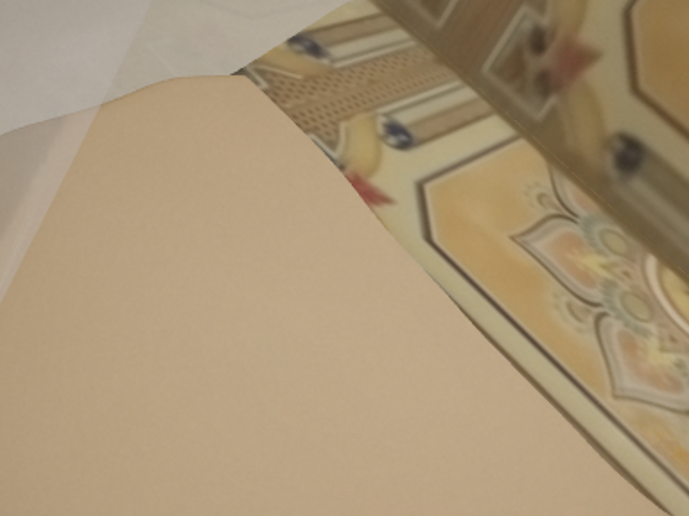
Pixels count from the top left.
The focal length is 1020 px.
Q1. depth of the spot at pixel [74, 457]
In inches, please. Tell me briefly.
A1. The spot at pixel [74, 457] is at a depth of 11 inches.

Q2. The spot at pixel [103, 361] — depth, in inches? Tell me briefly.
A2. From where the picture was taken, the spot at pixel [103, 361] is about 13 inches away.

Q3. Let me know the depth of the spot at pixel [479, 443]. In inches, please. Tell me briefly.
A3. The depth of the spot at pixel [479, 443] is 14 inches.

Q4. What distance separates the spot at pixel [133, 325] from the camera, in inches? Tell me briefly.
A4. The spot at pixel [133, 325] lies at roughly 13 inches from the camera.

